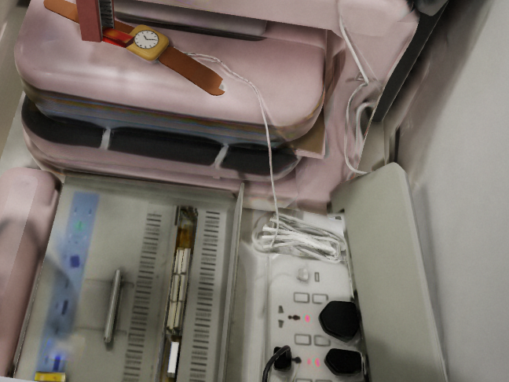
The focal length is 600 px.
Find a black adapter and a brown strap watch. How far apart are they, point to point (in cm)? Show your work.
Black adapter: at (347, 367), depth ≈ 74.6 cm
Brown strap watch: at (209, 79), depth ≈ 72.8 cm
Offset across the image ≈ 39.1 cm
Depth offset = 74.6 - 72.8 = 1.8 cm
Distance = √(offset across the image² + depth offset²) = √(39.1² + 1.8²) = 39.1 cm
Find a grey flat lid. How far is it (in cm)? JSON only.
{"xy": [401, 288], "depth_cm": 71.2}
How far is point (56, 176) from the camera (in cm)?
84.4
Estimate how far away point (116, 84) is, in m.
0.724
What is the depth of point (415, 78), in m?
0.882
